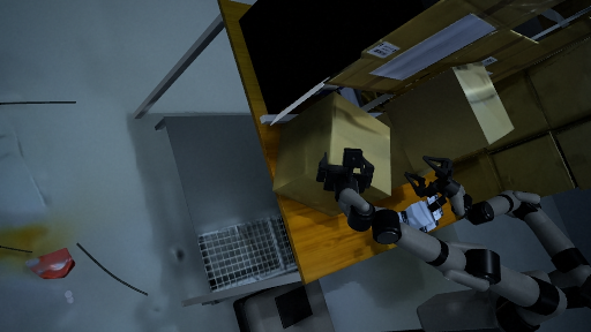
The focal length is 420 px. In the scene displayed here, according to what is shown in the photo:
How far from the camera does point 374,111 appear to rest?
1.783 m

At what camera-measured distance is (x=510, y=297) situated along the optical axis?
1061 millimetres

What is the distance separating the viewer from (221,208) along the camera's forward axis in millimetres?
2093

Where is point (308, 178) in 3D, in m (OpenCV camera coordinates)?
(0.038, 0.035, 1.206)

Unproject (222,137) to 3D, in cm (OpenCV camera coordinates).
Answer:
(-39.2, -15.1, 224.7)

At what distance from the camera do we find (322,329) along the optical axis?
7.009 feet

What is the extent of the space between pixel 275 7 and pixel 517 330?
1170mm

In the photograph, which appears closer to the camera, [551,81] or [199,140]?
[551,81]

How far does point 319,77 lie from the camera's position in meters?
1.228

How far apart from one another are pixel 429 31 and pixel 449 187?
1.528 ft

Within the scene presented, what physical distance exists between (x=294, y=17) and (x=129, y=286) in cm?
130.1

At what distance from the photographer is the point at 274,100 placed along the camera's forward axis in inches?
54.20

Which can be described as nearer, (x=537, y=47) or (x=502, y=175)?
(x=537, y=47)

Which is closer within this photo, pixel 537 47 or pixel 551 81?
pixel 537 47

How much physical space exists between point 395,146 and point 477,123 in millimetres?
283

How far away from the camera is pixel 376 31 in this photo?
1075 mm

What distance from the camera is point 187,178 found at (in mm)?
2029
